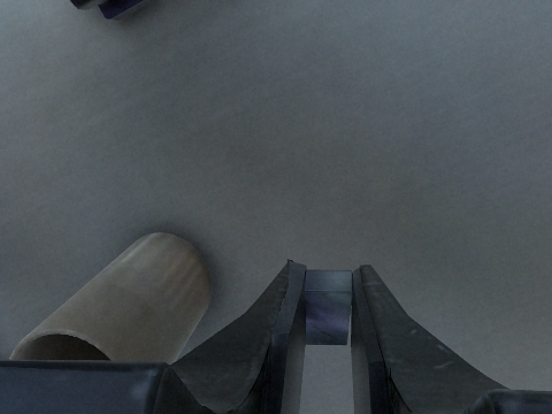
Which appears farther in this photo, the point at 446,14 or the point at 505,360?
the point at 505,360

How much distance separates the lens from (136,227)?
1.003 feet

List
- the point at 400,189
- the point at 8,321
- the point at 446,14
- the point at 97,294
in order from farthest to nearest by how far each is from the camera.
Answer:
the point at 8,321 > the point at 400,189 > the point at 446,14 > the point at 97,294

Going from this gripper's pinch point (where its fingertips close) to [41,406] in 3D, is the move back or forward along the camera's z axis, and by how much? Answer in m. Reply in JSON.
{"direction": "back", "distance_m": 0.109}

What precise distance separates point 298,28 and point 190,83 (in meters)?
0.056

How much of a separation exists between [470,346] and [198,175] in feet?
0.524

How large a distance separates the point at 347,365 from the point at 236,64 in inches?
6.31

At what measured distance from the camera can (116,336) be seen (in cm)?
21.2

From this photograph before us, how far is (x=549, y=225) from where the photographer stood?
0.903 feet

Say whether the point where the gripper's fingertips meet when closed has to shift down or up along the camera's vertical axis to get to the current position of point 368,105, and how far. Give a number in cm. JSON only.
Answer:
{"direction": "up", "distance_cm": 5.9}

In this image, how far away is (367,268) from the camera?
139mm

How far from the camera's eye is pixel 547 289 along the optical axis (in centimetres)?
28.3

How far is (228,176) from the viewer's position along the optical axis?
0.291 m

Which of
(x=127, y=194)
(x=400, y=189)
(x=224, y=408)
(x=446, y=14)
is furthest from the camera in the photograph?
(x=127, y=194)

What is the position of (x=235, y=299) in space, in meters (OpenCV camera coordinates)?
(-0.021, 0.047, 0.309)

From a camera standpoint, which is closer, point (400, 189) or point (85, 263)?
point (400, 189)

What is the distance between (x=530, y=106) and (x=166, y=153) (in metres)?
0.170

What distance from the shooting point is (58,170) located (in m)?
0.303

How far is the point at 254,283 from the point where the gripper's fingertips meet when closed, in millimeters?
165

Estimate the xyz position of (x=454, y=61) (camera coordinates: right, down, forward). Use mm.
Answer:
(79, -64, 262)

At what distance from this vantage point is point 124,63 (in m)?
0.284

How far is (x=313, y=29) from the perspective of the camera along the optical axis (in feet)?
0.876

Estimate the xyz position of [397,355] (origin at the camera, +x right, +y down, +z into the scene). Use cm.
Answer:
(1.8, 2.2, 8.8)

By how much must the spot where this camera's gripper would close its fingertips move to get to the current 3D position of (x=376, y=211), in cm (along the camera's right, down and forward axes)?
(3.6, -1.1, 14.2)

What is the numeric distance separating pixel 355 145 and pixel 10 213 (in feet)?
0.587

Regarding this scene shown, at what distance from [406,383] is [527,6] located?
224 mm
